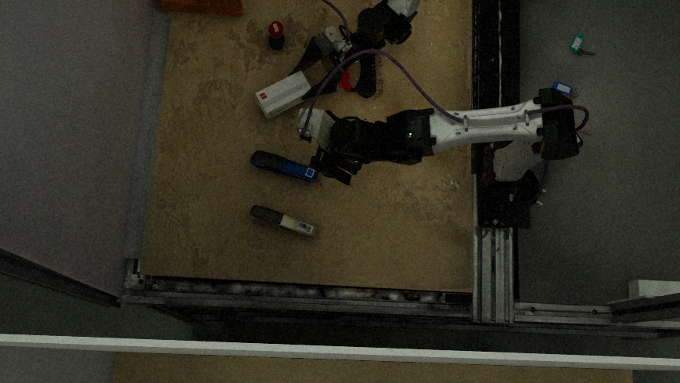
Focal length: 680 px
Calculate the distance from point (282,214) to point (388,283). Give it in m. ~0.27 m.
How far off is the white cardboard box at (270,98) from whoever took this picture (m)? ~1.48 m.
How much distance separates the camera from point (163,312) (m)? ~1.67 m.
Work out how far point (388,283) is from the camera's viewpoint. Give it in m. ~1.46 m.
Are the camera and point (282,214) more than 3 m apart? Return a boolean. False
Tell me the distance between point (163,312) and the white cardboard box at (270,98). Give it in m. ~0.60 m.
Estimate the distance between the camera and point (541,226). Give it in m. ~1.52 m.
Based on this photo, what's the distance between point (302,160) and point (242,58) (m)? ~0.27 m.
